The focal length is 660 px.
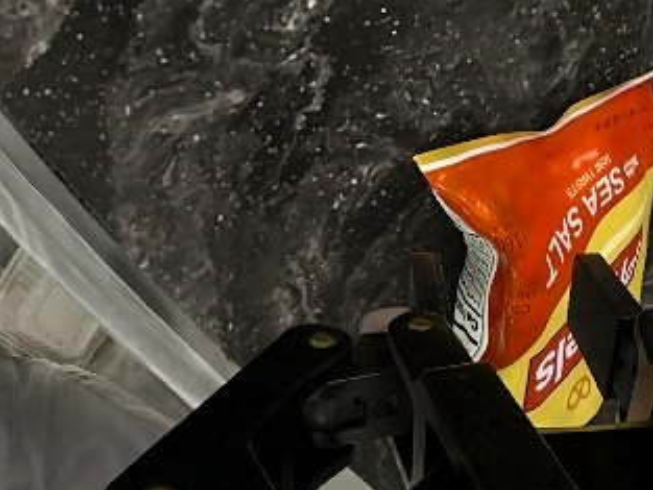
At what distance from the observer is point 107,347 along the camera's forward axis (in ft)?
2.57

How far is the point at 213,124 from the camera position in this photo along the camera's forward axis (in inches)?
7.87

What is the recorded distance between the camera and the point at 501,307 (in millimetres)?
213

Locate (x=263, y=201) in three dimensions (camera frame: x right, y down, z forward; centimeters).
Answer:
(-2.0, -1.4, 21.4)

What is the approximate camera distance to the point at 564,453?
88mm

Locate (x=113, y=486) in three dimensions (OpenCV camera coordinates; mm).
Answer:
(-28, 32, 81)

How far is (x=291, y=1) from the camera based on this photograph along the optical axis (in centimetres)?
19.1

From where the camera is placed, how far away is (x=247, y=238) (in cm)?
21.7

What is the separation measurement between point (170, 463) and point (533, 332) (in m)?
0.15

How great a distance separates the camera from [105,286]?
0.38 meters

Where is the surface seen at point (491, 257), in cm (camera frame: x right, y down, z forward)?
(5.5, 0.4, 21.4)

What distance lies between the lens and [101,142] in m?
0.19

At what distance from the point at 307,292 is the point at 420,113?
7.3 cm

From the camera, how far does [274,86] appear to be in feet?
0.66
